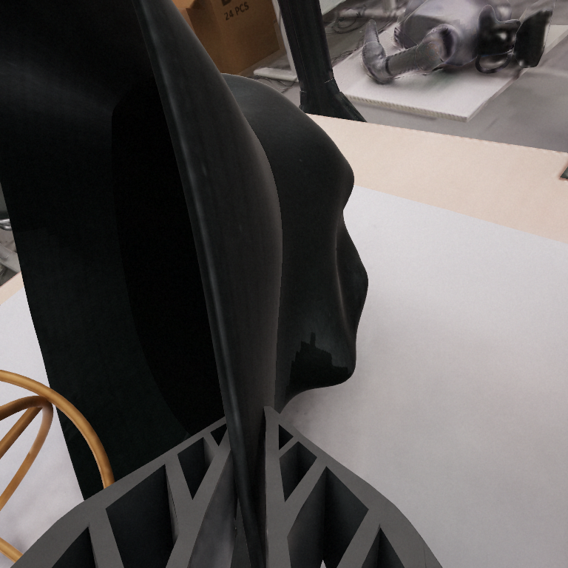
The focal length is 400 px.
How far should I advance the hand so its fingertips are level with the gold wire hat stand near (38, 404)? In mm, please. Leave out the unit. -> 95
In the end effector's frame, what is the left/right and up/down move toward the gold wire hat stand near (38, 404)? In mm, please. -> 111 to the left, 58 down
